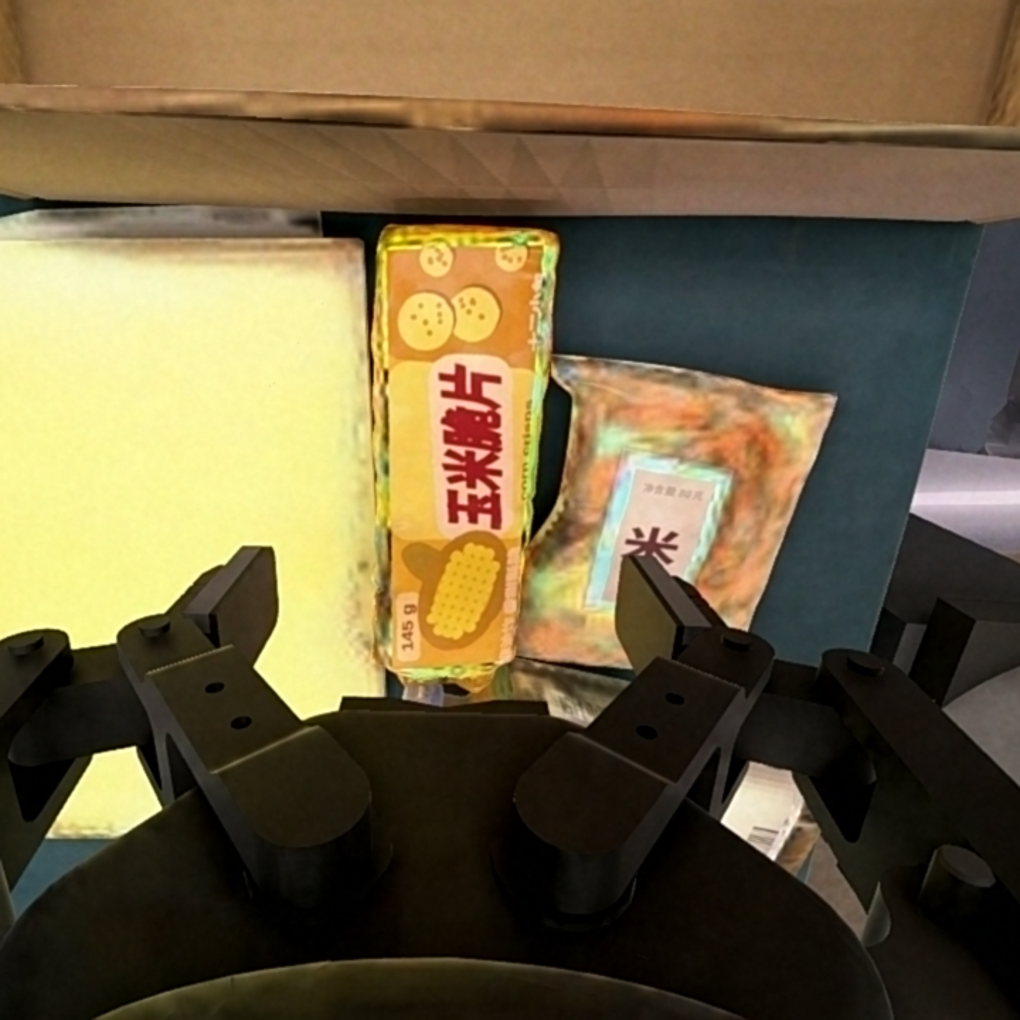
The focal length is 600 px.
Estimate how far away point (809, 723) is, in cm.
9.7
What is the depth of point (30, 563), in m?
0.270
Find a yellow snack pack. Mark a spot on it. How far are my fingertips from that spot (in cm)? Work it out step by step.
Where the fingertips would meet: pixel (447, 576), depth ≈ 15.5 cm
Yellow snack pack: pixel (446, 444), depth ≈ 21.0 cm
Forward = object depth − fingertip depth = 21.0 − 15.5 = 5.5 cm
Right of the fingertips ≈ 0.0 cm
Down from the fingertips ≈ -4.0 cm
Distance = √(forward² + right² + down²) = √(5.5² + 0.0² + (-4.0)²) = 6.8 cm
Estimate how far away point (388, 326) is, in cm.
19.7
